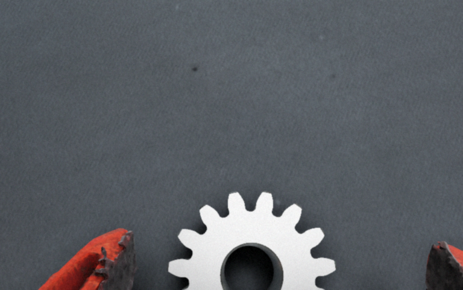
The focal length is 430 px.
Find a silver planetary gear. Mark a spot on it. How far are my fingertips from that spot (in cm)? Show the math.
Where the fingertips would meet: pixel (274, 272), depth ≈ 9.7 cm
Silver planetary gear: pixel (280, 238), depth ≈ 10.8 cm
Forward = object depth - fingertip depth = 10.8 - 9.7 = 1.1 cm
Right of the fingertips ≈ 0.2 cm
Down from the fingertips ≈ -0.5 cm
Straight-line distance = √(forward² + right² + down²) = √(1.1² + 0.2² + (-0.5)²) = 1.2 cm
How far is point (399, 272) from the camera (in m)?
0.13
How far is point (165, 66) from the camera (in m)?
0.15
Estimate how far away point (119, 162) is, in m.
0.14
